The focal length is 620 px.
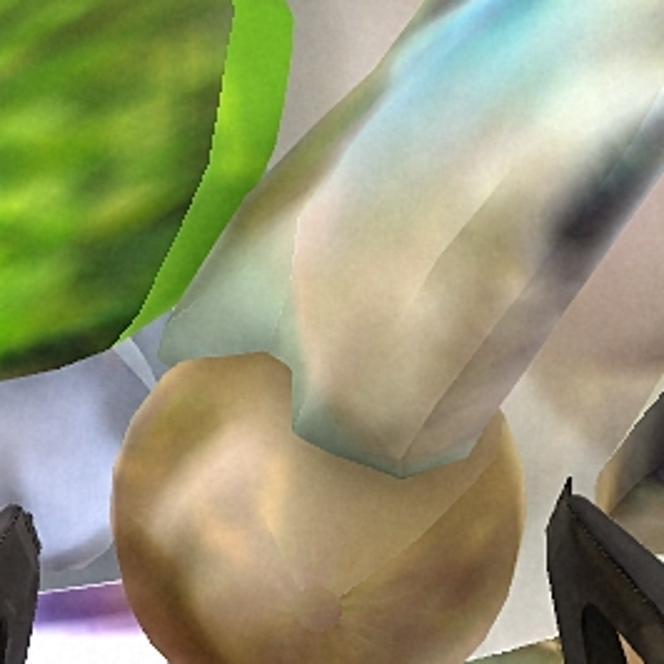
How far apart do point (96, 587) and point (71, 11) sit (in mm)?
101

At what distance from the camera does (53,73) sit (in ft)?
0.25

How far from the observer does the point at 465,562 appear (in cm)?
7.3

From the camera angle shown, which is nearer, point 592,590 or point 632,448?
point 592,590

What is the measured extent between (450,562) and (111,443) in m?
0.07

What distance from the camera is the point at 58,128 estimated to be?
78 millimetres

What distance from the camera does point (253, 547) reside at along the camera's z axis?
6.7 centimetres

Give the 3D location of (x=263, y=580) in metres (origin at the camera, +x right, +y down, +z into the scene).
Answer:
(-0.007, 0.028, 0.066)

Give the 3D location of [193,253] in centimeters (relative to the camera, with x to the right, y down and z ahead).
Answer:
(-2.0, -1.1, 8.7)

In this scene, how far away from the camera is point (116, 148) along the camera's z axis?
3.08 inches

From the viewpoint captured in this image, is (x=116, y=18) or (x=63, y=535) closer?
(x=116, y=18)

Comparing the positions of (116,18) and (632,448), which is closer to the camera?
(116,18)

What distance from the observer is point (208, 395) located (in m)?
0.08

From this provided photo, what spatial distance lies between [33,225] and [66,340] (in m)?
0.02

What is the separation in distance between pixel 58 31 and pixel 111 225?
0.102ft

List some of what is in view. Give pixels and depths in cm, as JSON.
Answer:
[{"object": "onion", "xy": [368, 620], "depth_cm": 6.7}]

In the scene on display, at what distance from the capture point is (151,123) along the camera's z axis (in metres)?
0.08

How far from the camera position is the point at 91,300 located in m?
0.08
